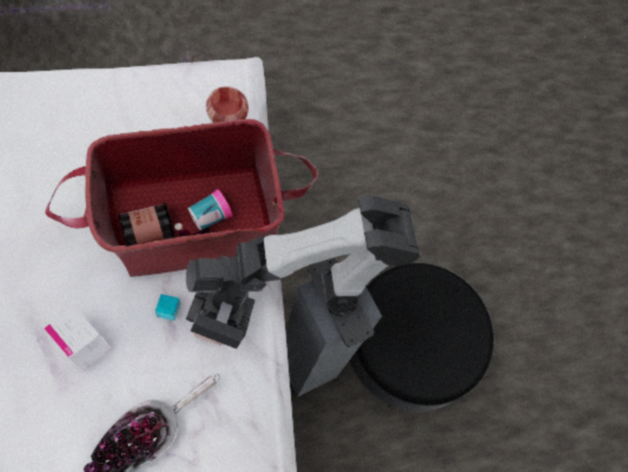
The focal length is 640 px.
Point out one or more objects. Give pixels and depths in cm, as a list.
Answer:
- teal block [169,308]: 133.4 cm
- white box [70,339]: 120.6 cm

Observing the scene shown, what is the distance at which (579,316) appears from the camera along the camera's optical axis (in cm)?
225.9

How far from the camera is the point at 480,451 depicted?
6.686 ft

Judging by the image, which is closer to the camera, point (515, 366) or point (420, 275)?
point (420, 275)

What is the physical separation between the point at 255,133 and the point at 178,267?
33.0 cm

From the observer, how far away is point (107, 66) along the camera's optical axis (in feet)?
8.02

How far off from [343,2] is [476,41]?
23.09 inches

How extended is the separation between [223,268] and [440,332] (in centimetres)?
101.2

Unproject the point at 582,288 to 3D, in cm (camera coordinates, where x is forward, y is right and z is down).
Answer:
(230.5, 97.8, 19.1)

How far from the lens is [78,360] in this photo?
123.4 cm

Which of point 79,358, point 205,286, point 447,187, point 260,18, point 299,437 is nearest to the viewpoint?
point 205,286

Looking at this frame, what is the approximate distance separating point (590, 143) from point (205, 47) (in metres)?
1.59

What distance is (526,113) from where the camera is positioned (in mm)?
2584

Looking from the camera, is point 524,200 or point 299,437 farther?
point 524,200

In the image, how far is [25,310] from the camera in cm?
134.1

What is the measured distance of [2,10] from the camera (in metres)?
2.49

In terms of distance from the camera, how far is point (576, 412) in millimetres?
2122

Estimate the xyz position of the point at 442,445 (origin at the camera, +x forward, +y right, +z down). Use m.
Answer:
(2.032, 0.409, 0.666)
